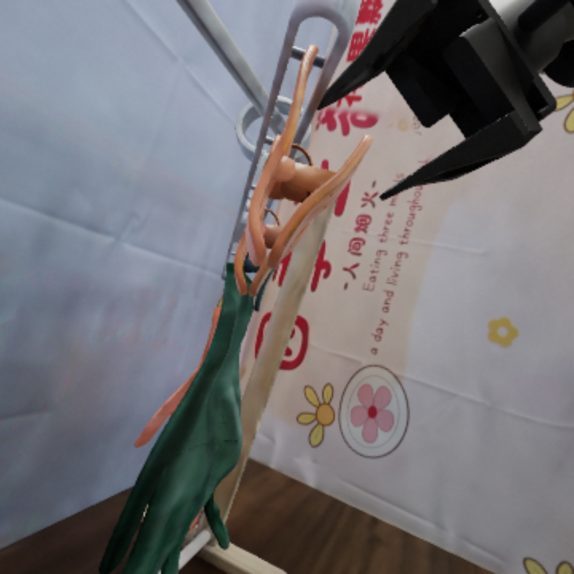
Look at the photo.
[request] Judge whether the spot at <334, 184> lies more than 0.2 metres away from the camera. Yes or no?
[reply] No
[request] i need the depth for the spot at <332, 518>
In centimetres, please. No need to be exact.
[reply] 64
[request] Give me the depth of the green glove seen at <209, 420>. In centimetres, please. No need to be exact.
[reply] 23
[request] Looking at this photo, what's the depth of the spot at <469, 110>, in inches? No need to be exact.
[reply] 11
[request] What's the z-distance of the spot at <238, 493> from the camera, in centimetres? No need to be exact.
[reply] 63
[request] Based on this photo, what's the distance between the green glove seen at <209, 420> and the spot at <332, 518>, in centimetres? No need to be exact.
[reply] 51
